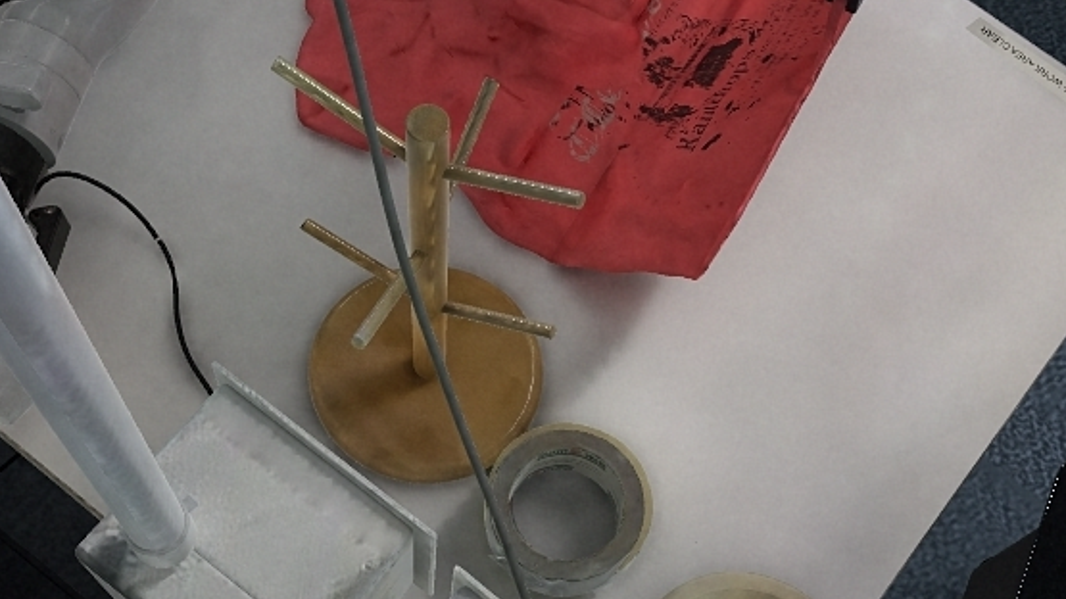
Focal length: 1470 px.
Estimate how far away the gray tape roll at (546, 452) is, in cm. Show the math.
Actual span ≈ 10.7 cm
Opposite edges: (547, 432), (601, 585)
Span in pixels = √((601 − 547)² + (585 − 432)²) = 162 px
Distance from the camera = focal length × actual span ÷ span in pixels = 1470 × 10.7 ÷ 162 = 97.1 cm
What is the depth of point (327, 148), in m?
1.114
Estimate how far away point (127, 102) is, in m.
1.113
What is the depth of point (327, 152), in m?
1.113
